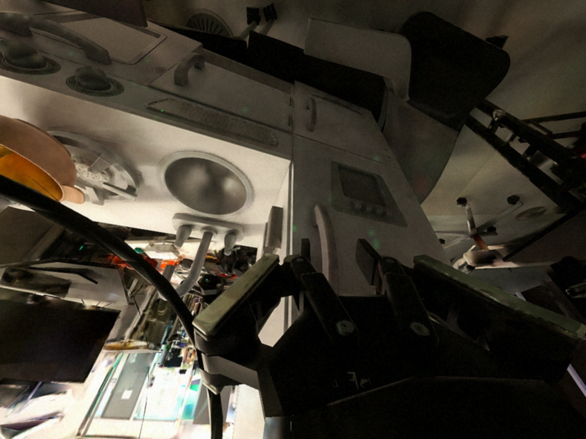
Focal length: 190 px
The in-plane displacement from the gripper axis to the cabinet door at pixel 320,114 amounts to 19 mm right and 183 mm up.
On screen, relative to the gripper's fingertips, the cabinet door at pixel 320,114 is higher.
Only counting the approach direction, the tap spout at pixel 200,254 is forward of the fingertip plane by 194 mm.
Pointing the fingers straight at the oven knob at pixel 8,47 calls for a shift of 375 mm left and 203 mm up.
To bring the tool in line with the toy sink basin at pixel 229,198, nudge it left.
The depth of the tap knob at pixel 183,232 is 405 mm.
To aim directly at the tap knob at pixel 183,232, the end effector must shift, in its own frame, down.
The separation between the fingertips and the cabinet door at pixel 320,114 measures 402 mm.
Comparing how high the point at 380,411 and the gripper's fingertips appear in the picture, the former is lower.
